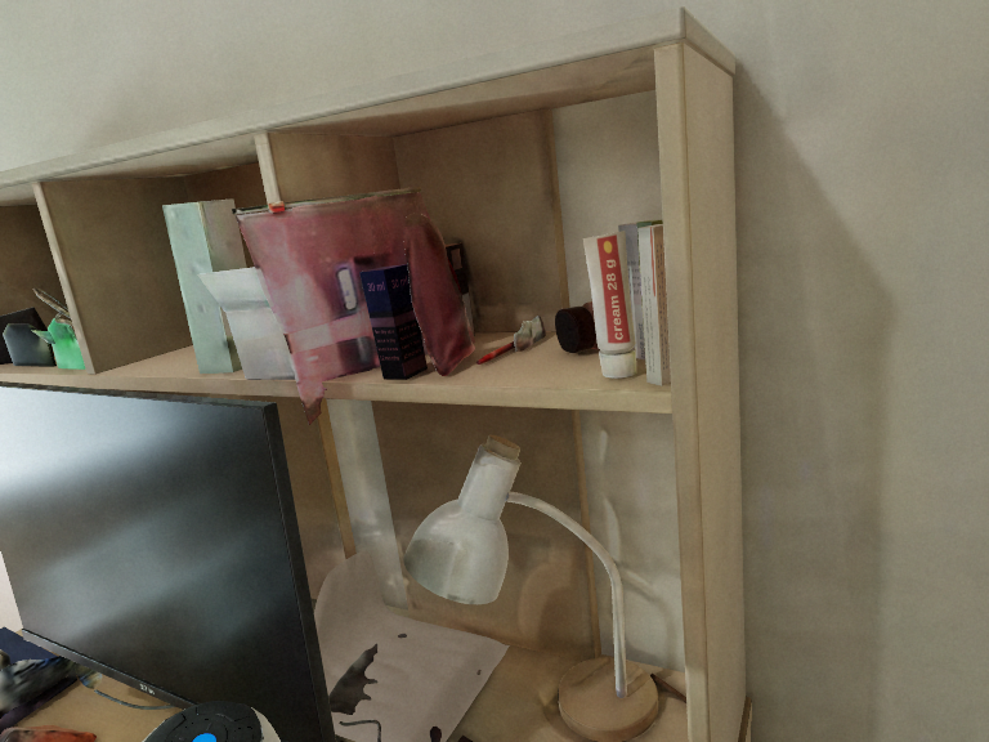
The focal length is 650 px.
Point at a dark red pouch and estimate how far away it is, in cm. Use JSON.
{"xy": [433, 316], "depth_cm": 63.6}
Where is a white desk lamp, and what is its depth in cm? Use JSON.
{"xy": [614, 711], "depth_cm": 78.8}
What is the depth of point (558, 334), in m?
0.675
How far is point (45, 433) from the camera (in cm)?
69.5
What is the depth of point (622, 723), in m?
0.770
